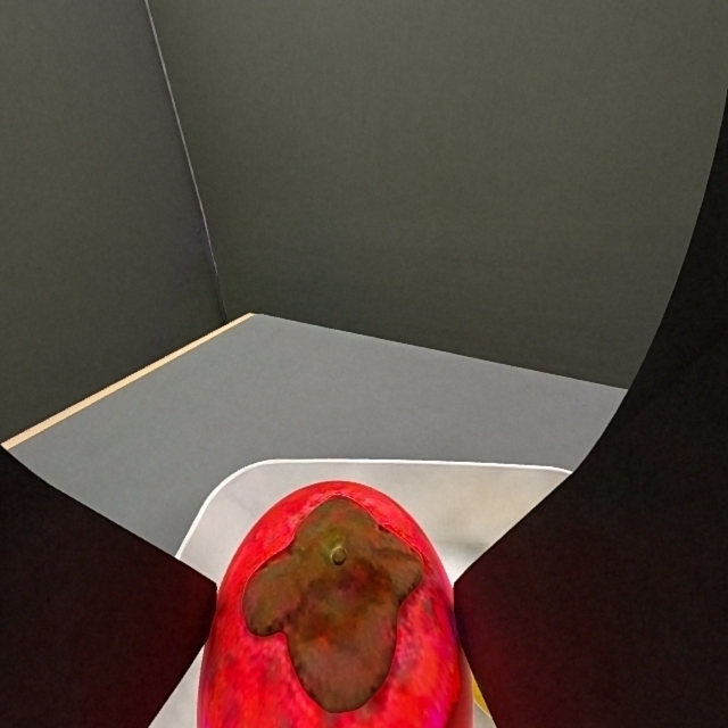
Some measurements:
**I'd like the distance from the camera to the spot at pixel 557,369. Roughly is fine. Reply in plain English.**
The range from the camera to the spot at pixel 557,369 is 44 in.

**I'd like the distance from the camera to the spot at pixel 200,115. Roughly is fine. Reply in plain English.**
The range from the camera to the spot at pixel 200,115 is 45 in.

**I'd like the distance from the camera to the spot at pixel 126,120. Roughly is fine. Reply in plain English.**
The range from the camera to the spot at pixel 126,120 is 42 in.

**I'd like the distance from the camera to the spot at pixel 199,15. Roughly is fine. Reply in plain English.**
The range from the camera to the spot at pixel 199,15 is 38 in.

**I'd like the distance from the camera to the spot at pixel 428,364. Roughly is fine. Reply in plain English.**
The range from the camera to the spot at pixel 428,364 is 20 in.

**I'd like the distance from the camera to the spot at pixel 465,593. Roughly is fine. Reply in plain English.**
The range from the camera to the spot at pixel 465,593 is 3 in.

